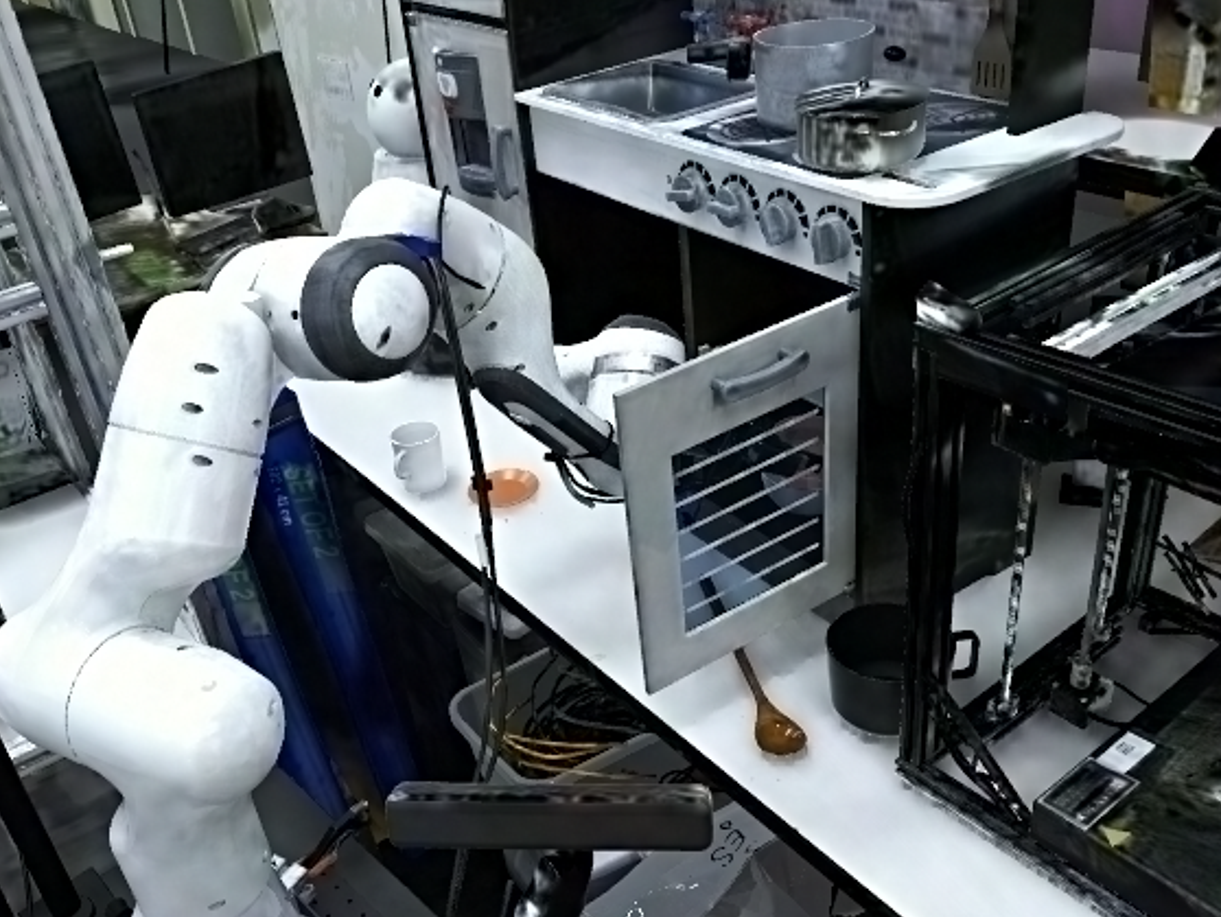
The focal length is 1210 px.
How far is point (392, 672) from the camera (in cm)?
227.3
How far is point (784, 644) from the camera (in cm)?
136.3
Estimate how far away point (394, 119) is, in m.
1.839
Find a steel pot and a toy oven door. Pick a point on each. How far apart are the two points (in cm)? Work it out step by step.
Steel pot: pixel (906, 134), depth ≈ 106.7 cm
Toy oven door: pixel (756, 414), depth ≈ 111.0 cm
Difference across the image ≈ 27.5 cm
Depth difference = 111.0 - 106.7 = 4.3 cm
Distance = sqrt(difference across the image^2 + depth difference^2) = sqrt(27.5^2 + 4.3^2) = 27.8 cm
